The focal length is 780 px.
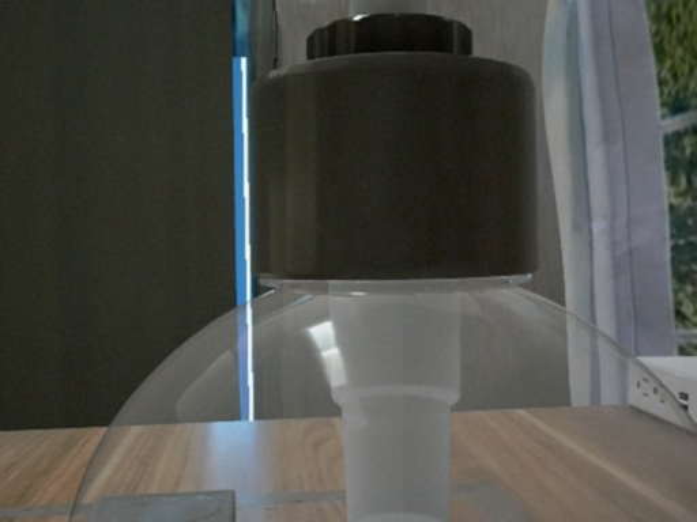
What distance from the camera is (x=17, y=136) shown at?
1.77m

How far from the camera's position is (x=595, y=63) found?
0.84 meters

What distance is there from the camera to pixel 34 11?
1.76m

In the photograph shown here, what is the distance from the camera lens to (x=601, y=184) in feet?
2.82

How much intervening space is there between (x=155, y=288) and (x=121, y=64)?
522mm

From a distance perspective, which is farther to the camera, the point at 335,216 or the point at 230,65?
the point at 230,65

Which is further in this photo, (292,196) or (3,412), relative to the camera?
(3,412)

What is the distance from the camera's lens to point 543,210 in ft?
6.50

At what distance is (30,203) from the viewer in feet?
5.80

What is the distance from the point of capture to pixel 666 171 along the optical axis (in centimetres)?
75.8

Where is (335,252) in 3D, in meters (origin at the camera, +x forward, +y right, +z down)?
(0.071, -0.001, -0.001)

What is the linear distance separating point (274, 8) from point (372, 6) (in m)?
1.91

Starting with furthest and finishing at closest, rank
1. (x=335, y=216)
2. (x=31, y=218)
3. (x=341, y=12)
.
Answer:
(x=341, y=12), (x=31, y=218), (x=335, y=216)

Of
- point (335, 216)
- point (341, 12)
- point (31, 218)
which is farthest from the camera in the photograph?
point (341, 12)

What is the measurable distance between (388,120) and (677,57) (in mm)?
745

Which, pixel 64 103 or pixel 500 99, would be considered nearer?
pixel 500 99

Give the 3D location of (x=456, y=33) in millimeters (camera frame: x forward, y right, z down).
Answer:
(79, 11, -23)

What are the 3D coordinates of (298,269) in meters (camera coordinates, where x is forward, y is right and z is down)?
(0.073, -0.005, 0.001)

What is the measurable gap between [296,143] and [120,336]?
182.6 centimetres

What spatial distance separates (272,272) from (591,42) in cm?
84.9

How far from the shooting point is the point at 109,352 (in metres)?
1.81

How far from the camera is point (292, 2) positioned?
1.89 meters
